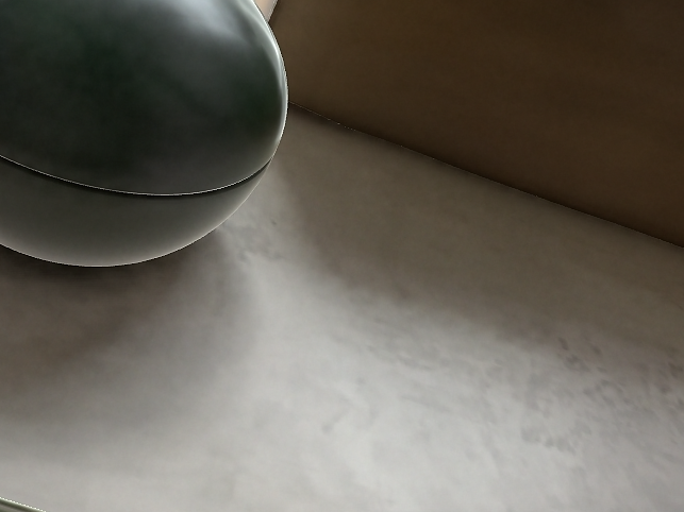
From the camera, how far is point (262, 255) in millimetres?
209

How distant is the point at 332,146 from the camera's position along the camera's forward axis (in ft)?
0.85

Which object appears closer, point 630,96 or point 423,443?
point 423,443

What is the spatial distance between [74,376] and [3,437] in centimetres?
1.8

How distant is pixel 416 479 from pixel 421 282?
0.06m

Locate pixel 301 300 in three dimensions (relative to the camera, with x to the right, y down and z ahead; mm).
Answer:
(-9, 9, 202)

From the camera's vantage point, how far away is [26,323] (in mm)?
167

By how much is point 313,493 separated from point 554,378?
0.08 meters

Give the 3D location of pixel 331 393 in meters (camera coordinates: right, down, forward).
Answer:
(-0.002, 0.027, 0.184)

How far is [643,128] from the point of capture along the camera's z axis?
268mm

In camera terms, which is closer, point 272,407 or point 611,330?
point 272,407

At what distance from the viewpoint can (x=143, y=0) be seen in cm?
15.6

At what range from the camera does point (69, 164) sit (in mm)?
151

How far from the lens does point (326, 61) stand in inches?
10.03

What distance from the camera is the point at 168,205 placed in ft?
0.53

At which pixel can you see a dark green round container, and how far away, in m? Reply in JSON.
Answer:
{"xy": [99, 218], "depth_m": 0.159}

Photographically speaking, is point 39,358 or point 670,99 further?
point 670,99

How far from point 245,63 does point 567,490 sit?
4.13 inches
